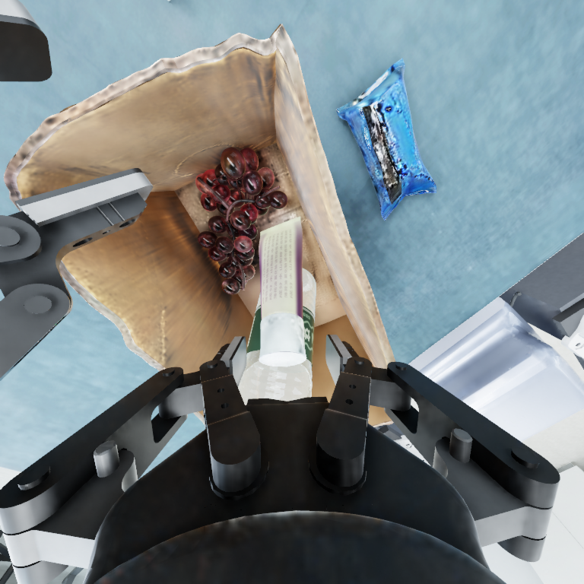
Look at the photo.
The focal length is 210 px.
[request] what's the side-to-side gap from the fingers to the dark red grapes near (226, 199)
Measure in cm. Leave out the unit. Use signs: + is right.
[reply] -5.7
[request] what's the side-to-side gap from the fingers to the white container near (275, 242)
Measure in cm. Leave out the unit. Positive means right.
[reply] -1.0
[request] what's the side-to-side gap from the fingers to the blue snack packet near (389, 139)
Measure in cm. Leave out the unit. Use signs: + is right.
[reply] 9.4
[request] what's the side-to-side gap from the fingers to pixel (420, 161)
Measure in cm. Leave out the unit. Positive means right.
[reply] 13.0
[request] what's the side-to-side gap from the fingers to pixel (375, 138)
Measure in cm. Leave out the unit. Use signs: + is right.
[reply] 8.1
